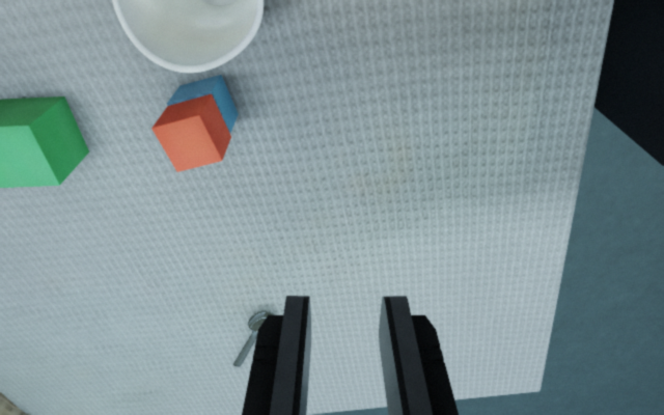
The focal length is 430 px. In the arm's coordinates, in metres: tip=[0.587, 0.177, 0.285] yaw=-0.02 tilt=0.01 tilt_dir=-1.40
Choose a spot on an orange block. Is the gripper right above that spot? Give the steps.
Orange block: at (189, 127)
Where the gripper would land: (336, 58)
Error right in the picture ≈ -0.097 m
Error up in the picture ≈ -0.022 m
Picture right, in the arm's axes = (cos(yaw), sin(yaw)) = (cos(-0.02), sin(-0.02)) = (1.000, -0.020)
Picture up, in the arm's axes = (-sin(yaw), cos(yaw)) = (0.020, 1.000)
Move = error right × picture right + error up × picture up = -0.097 × (1.000, -0.020) + (-0.022) × (0.020, 1.000) = (-0.097, -0.020) m
New position = tip + move = (0.587, 0.177) + (-0.097, -0.020) = (0.490, 0.157) m
Length of the move = √((-0.097)² + (-0.020)²) = 0.099 m
Lined up (within 0.02 m)? 0.099 ≥ 0.02, so no
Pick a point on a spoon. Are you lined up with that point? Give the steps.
Spoon: at (254, 327)
Where the gripper would land: (336, 58)
Error right in the picture ≈ -0.095 m
Error up in the picture ≈ -0.315 m
Picture right, in the arm's axes = (cos(yaw), sin(yaw)) = (cos(-0.02), sin(-0.02)) = (1.000, -0.020)
Picture up, in the arm's axes = (-sin(yaw), cos(yaw)) = (0.020, 1.000)
Move = error right × picture right + error up × picture up = -0.095 × (1.000, -0.020) + (-0.315) × (0.020, 1.000) = (-0.101, -0.313) m
New position = tip + move = (0.587, 0.177) + (-0.101, -0.313) = (0.486, -0.136) m
Length of the move = √((-0.101)² + (-0.313)²) = 0.329 m
Lined up (within 0.02 m)? 0.329 ≥ 0.02, so no
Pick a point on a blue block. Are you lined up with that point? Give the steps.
Blue block: at (222, 91)
Where the gripper would land: (336, 58)
Error right in the picture ≈ -0.086 m
Error up in the picture ≈ -0.021 m
Picture right, in the arm's axes = (cos(yaw), sin(yaw)) = (cos(-0.02), sin(-0.02)) = (1.000, -0.020)
Picture up, in the arm's axes = (-sin(yaw), cos(yaw)) = (0.020, 1.000)
Move = error right × picture right + error up × picture up = -0.086 × (1.000, -0.020) + (-0.021) × (0.020, 1.000) = (-0.086, -0.019) m
New position = tip + move = (0.587, 0.177) + (-0.086, -0.019) = (0.501, 0.158) m
Length of the move = √((-0.086)² + (-0.019)²) = 0.088 m
Lined up (within 0.02 m)? 0.088 ≥ 0.02, so no
